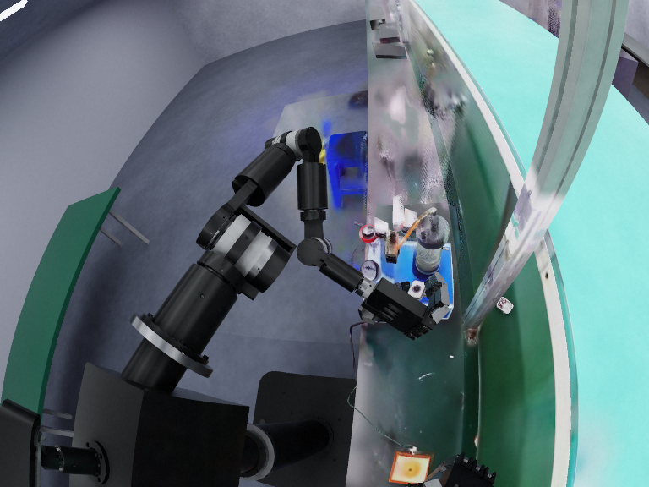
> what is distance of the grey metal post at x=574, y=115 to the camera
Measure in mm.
about 170 mm
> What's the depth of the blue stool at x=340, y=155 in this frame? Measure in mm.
about 1797 mm
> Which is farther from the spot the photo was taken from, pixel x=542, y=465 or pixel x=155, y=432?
pixel x=542, y=465
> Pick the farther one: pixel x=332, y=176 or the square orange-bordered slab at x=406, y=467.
pixel x=332, y=176
